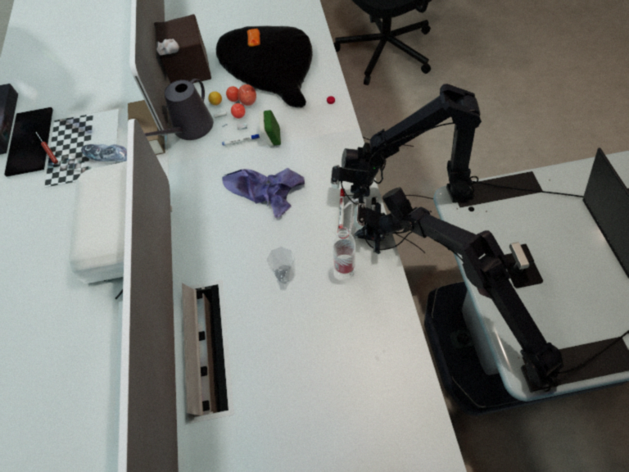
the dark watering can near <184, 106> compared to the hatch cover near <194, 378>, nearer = The hatch cover.
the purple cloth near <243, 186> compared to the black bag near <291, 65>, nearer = The purple cloth.
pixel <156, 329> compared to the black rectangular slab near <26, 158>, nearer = Pixel <156, 329>.
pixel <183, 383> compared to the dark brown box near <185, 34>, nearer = Pixel <183, 383>.
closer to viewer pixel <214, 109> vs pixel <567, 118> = Pixel <214, 109>.
